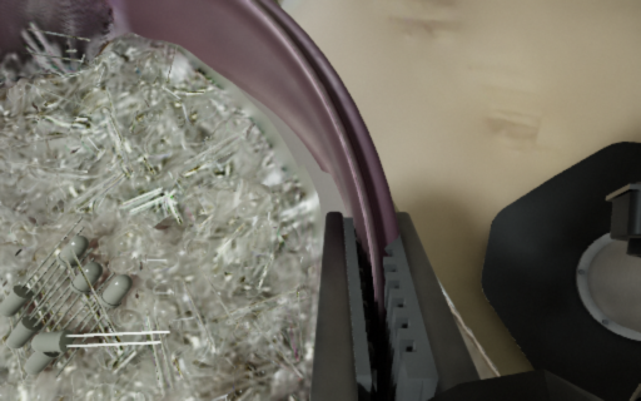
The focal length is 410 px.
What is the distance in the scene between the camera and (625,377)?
774mm

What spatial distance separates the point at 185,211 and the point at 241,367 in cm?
4.6

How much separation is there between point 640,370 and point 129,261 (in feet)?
3.201

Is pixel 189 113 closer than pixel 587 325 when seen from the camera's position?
Yes

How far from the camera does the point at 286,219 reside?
0.104 meters

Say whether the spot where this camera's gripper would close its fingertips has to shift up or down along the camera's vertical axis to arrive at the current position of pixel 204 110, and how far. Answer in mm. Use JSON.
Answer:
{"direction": "up", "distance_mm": 38}

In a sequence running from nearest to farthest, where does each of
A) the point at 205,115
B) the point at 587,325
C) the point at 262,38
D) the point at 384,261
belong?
the point at 384,261 → the point at 262,38 → the point at 205,115 → the point at 587,325

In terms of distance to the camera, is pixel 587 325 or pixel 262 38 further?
pixel 587 325

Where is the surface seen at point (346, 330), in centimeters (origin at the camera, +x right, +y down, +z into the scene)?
(0.4, 1.9, 5.9)

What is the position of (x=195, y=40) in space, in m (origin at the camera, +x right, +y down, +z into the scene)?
(-0.039, -0.050, 0.128)

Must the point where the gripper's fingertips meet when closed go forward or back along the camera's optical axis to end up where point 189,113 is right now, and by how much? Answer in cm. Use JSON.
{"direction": "forward", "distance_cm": 2.7}

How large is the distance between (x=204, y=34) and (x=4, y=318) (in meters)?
0.105

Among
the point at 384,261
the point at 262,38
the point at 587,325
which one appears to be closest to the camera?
the point at 384,261

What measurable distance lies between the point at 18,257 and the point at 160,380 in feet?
0.226

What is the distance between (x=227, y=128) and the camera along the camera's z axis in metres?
0.114

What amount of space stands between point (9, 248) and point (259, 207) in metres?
0.086

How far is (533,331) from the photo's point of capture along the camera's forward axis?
834 mm

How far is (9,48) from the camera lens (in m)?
0.139

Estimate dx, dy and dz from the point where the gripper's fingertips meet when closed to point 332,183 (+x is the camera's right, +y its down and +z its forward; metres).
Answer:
(-0.006, -0.017, 0.028)

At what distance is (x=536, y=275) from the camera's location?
0.849 meters

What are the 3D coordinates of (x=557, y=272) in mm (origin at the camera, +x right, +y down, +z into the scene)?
(486, 147, 837)

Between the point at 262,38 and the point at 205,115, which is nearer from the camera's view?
the point at 262,38

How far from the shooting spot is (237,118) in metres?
0.112

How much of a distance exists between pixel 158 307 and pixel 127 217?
0.028 meters

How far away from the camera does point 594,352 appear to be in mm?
796

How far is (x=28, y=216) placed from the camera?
13.9 cm

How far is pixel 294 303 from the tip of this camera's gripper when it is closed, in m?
0.027
